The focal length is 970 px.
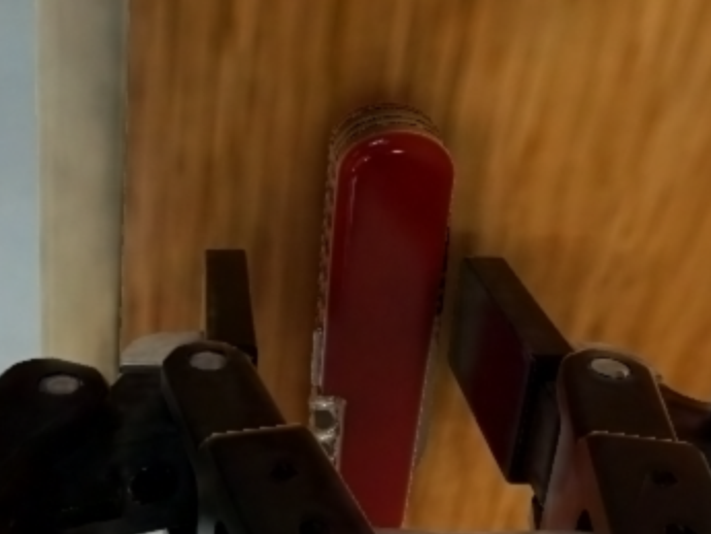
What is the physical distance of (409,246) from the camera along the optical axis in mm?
160

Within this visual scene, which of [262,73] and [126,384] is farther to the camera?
[262,73]

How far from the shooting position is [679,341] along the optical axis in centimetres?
20.1

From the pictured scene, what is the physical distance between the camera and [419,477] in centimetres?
21.3

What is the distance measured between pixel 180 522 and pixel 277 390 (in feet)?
0.240

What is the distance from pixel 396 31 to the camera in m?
0.162

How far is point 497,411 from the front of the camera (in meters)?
0.151

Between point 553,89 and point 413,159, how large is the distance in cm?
3.3

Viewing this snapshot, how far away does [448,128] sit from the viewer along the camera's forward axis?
0.564ft

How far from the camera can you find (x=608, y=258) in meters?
0.190

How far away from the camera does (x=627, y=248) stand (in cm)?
18.9

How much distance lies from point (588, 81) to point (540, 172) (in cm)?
1.7

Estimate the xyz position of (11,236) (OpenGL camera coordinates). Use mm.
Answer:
(-112, 10, -307)

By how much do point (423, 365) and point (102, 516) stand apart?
0.071 metres

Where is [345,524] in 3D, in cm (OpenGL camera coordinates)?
(-0.1, -2.3, -8.9)

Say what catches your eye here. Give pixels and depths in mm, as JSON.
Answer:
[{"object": "red penknife", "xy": [369, 403], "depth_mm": 176}]
